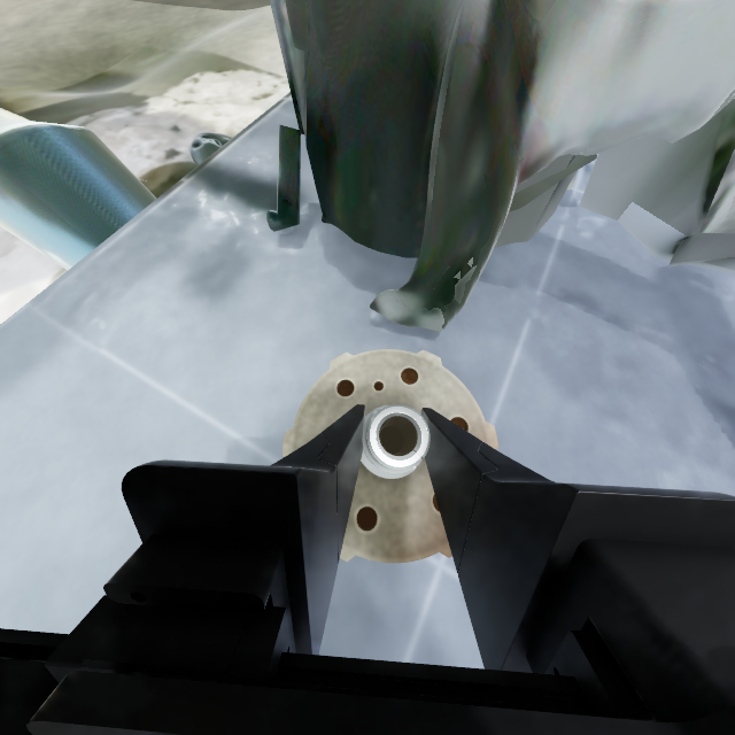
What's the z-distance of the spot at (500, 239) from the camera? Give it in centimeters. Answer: It's 17.2 cm away.
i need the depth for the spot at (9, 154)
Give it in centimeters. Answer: I'd estimate 21.3 cm.
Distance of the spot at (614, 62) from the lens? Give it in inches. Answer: 3.6 in from the camera.
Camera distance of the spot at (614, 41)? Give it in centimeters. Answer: Somewhere near 8.9 cm.
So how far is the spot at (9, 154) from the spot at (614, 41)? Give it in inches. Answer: 17.6 in or so.
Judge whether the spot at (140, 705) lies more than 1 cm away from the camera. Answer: yes
